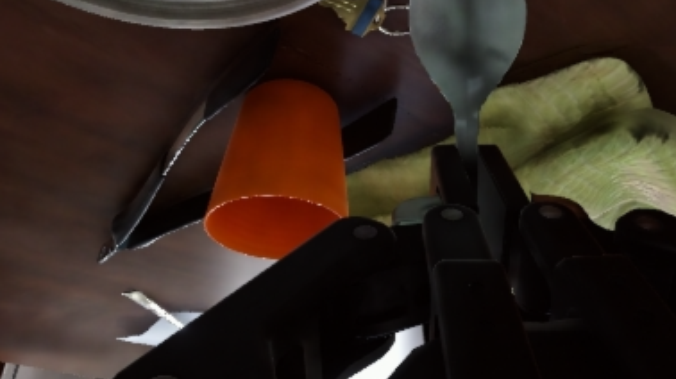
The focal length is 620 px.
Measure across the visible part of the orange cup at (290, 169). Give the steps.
Actual span ≈ 10.3 cm
Edges: (262, 257), (318, 87)
Span in pixels = √((318 − 262)² + (257 − 87)²) = 179 px
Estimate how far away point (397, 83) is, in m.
0.36
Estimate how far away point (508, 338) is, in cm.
8.7
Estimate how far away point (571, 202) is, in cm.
14.3
